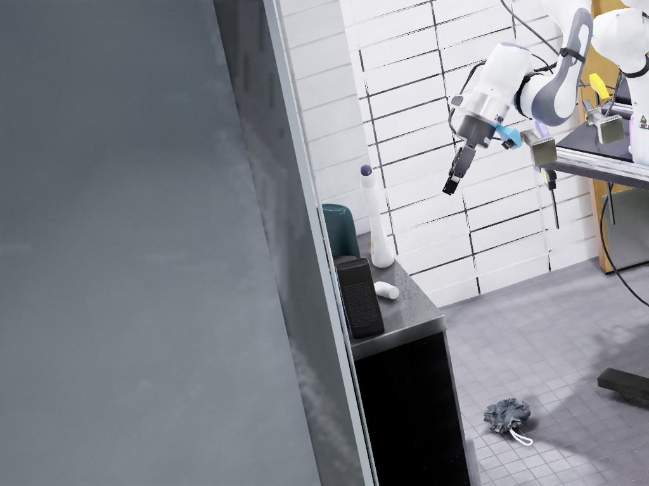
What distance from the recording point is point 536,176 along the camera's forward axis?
602.3 centimetres

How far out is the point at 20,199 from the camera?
14.250 ft

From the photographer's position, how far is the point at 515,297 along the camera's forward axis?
6087mm

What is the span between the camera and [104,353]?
4.557 metres

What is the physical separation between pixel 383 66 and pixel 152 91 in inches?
58.48

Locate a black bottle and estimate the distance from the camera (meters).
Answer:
(358,290), 4.173 meters

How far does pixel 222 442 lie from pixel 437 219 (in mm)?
1449

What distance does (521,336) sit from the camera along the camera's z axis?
5.893 meters

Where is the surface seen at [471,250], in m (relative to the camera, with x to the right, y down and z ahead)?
(0.432, 0.023, 6.060)

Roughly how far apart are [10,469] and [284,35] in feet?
4.321

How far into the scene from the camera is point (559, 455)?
5.351m

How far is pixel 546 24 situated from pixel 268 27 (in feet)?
7.016

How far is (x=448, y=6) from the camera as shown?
224.76 inches

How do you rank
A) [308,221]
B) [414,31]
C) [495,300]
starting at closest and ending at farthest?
[308,221]
[414,31]
[495,300]

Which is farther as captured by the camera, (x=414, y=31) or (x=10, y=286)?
(x=414, y=31)

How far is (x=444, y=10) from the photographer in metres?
5.710

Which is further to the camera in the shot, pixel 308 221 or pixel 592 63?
pixel 592 63

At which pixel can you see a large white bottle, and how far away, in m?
[382,245], 4.427 m

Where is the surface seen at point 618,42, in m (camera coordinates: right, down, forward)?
(0.682, -0.467, 4.779)

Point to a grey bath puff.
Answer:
(504, 412)
